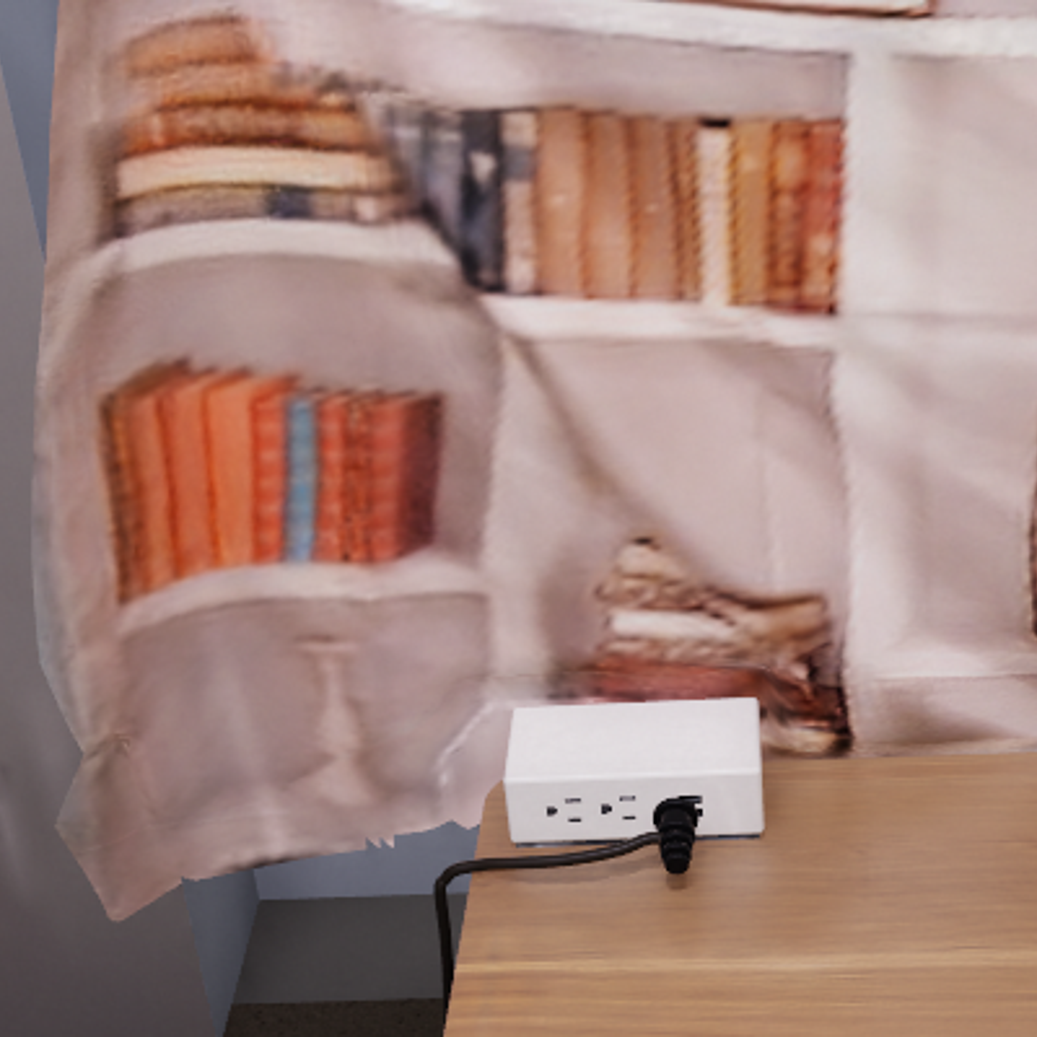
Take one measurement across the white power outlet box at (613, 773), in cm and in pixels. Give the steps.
Real size ≈ 13.9 cm
Opposite edges: (503, 778), (761, 767)
Size in the image = √((761 - 503)² + (778 - 767)²) = 258 px
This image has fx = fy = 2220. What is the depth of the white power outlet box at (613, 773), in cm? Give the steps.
Depth = focal length · real size / size in the image = 2220 · 13.9 / 258 = 119.6 cm
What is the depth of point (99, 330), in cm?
107.6
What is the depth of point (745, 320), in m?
1.132
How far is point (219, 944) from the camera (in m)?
2.365
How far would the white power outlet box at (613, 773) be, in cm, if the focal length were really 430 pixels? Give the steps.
Depth = focal length · real size / size in the image = 430 · 13.9 / 258 = 23.2 cm
